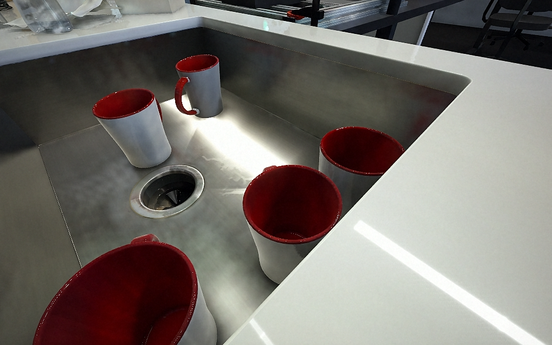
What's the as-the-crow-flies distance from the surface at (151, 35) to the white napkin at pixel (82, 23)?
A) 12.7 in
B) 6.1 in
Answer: B
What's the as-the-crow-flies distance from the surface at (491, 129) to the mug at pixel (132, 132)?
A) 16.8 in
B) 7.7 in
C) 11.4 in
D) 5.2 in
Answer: A
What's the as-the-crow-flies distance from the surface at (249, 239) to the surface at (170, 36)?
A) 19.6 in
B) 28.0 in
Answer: A
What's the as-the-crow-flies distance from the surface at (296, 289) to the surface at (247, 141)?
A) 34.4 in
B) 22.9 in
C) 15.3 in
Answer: C
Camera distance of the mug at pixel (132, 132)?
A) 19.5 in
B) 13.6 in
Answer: B
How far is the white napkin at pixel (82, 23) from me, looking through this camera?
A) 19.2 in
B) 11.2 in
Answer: A
